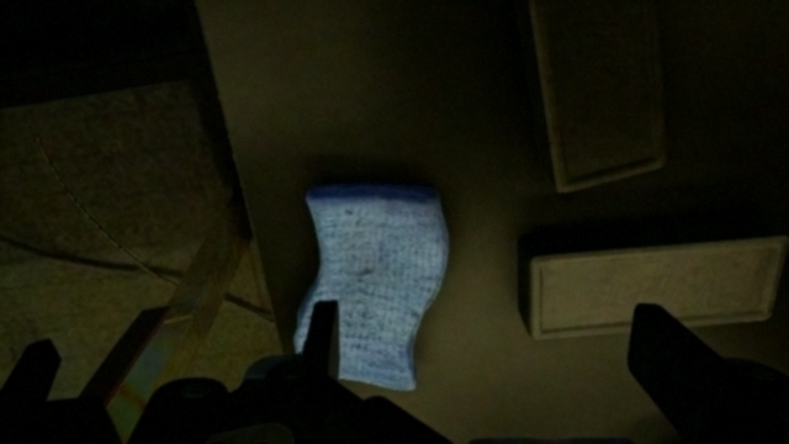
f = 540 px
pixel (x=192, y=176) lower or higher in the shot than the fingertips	higher
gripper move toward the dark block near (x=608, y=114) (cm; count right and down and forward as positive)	[+6.6, -5.6, +7.6]
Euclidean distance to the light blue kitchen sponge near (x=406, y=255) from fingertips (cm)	9.9
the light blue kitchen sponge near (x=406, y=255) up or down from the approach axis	down
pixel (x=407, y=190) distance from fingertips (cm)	10.7
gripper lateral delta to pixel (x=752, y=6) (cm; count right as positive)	+13.4
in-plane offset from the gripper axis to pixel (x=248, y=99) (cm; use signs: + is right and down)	[-9.2, -6.1]
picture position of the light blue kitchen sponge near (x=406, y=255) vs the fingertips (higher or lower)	higher
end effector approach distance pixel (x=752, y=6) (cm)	9.5
